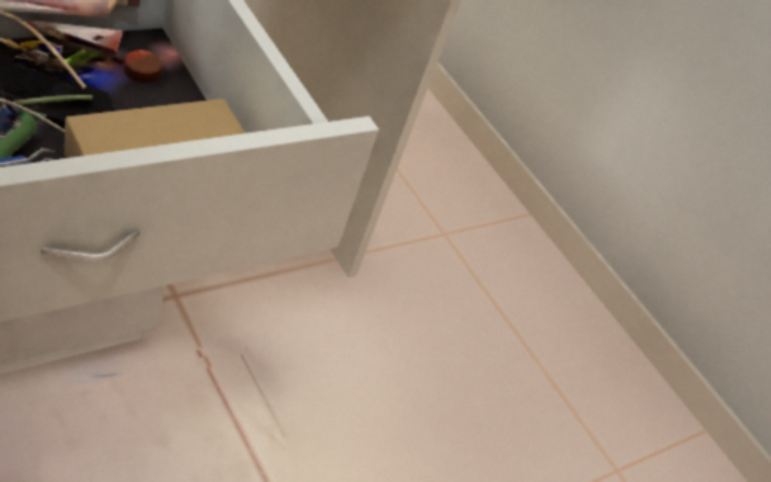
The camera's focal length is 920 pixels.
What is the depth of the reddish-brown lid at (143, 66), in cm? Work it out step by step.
Real span ~ 3.8 cm
Opposite edges: (123, 66), (162, 66)
Span in the image = 162 - 123 = 39 px
Distance from the camera = focal length * real span / span in the image = 920 * 3.8 / 39 = 89.6 cm
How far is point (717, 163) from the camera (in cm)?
150.6
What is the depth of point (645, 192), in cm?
164.7
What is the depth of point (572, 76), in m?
1.743
